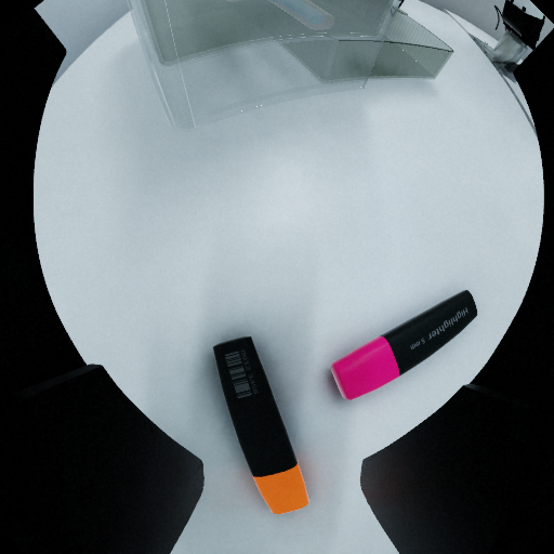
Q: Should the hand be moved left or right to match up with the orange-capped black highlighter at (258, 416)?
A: left
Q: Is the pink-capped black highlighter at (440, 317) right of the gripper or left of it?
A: right
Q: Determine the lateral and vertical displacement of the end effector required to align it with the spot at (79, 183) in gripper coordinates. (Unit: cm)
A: 15.2 centimetres to the left, 14.0 centimetres up
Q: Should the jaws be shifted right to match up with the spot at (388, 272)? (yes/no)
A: yes
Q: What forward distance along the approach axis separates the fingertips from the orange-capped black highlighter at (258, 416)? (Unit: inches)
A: 1.4 inches
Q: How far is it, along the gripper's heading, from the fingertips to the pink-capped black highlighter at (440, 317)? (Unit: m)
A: 0.048 metres
